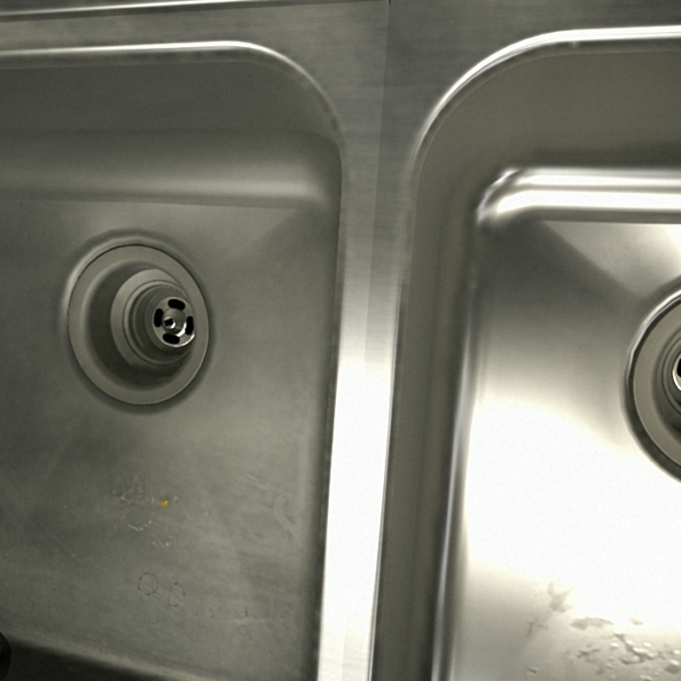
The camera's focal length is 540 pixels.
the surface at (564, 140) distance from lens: 10.9 inches
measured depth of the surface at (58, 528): 16.1 inches
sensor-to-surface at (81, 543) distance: 16.0 inches
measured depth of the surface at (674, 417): 13.1 inches
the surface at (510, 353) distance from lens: 12.5 inches
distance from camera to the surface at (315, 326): 13.5 inches
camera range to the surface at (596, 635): 12.7 inches
